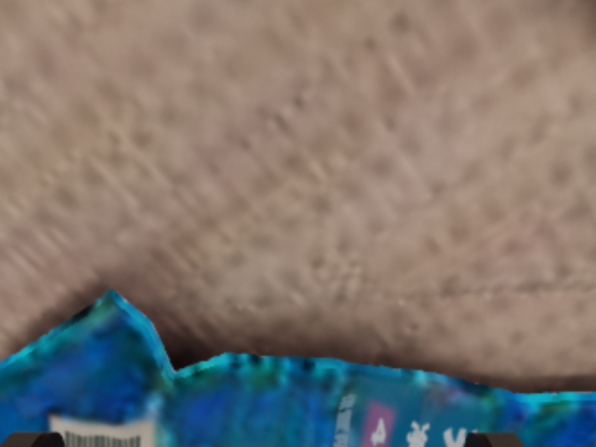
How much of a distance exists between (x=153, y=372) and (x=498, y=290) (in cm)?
8.6

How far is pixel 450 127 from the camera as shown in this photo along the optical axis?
11.6cm

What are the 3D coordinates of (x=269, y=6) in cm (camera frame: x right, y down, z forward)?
(-0.6, -4.1, 10.8)

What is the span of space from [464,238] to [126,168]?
3.12 inches

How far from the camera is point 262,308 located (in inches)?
5.15

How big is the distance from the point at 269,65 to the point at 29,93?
5.1 cm

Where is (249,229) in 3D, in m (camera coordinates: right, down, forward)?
(-0.011, 0.002, 0.123)

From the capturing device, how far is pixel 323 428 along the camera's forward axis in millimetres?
124

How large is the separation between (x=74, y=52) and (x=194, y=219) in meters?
0.041

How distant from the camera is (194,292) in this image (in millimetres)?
129

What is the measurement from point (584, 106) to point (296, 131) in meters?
0.060

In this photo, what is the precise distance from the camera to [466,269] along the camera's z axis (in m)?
0.127

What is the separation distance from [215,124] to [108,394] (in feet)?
0.218

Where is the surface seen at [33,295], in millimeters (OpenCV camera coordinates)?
(-67, 19, 129)

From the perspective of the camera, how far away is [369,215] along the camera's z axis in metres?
0.122

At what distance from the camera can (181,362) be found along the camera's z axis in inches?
5.37

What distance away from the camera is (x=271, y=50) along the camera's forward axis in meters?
0.110

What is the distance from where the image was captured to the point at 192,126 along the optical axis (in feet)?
0.378
